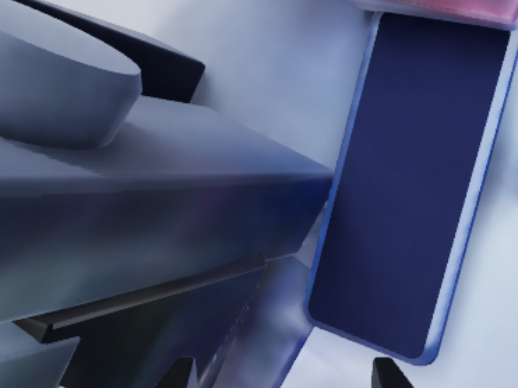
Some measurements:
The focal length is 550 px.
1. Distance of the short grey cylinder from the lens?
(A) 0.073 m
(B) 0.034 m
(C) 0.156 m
C
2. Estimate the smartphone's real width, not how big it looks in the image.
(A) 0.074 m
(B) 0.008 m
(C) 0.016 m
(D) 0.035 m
A
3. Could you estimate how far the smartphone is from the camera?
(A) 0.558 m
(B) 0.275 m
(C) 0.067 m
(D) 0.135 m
B
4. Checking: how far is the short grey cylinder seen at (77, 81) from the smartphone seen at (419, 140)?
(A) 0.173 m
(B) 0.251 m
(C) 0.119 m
A
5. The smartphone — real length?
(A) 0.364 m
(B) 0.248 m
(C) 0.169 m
C
